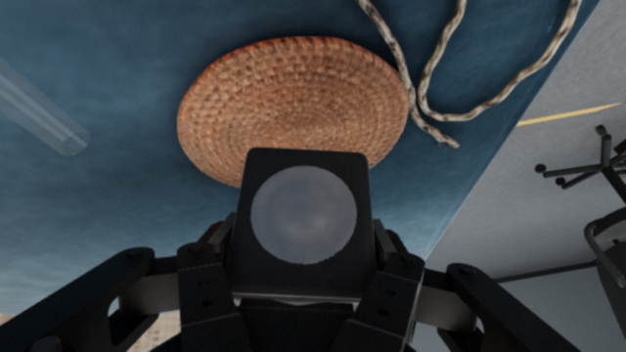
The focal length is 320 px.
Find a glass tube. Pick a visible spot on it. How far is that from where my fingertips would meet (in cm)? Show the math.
Where the fingertips would meet: pixel (304, 235), depth ≈ 15.4 cm
Glass tube: pixel (53, 121), depth ≈ 17.2 cm
Forward = object depth - fingertip depth = 17.2 - 15.4 = 1.8 cm
Right of the fingertips ≈ -13.7 cm
Down from the fingertips ≈ -5.8 cm
Straight-line distance = √(forward² + right² + down²) = √(1.8² + (-13.7)² + (-5.8)²) = 15.0 cm
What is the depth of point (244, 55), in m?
0.16
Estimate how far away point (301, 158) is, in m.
0.14
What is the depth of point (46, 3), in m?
0.14
